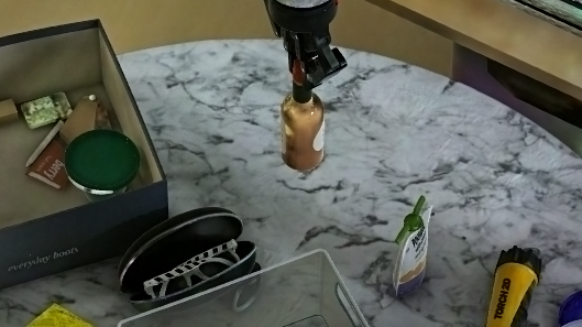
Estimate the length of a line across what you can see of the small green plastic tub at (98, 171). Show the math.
True size: about 8.9 cm
Opposite edges: (67, 173), (138, 151)
Apparent size = sqrt((138 - 67)^2 + (173 - 151)^2) = 74 px
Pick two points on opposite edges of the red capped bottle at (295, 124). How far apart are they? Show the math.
True size: about 4.9 cm
Opposite edges: (280, 124), (324, 124)
Apparent size = 324 - 280 = 44 px
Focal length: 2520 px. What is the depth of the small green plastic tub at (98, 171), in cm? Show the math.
Distance = focal length * true size / apparent size = 2520 * 8.9 / 74 = 303.1 cm
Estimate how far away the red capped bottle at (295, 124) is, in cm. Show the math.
Distance = focal length * true size / apparent size = 2520 * 4.9 / 44 = 280.6 cm
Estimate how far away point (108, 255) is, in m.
2.974
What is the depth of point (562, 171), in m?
3.041
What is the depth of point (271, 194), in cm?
303.4
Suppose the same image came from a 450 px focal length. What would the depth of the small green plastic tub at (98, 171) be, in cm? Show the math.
Distance = focal length * true size / apparent size = 450 * 8.9 / 74 = 54.1 cm
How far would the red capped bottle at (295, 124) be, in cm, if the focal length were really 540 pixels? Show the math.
Distance = focal length * true size / apparent size = 540 * 4.9 / 44 = 60.1 cm
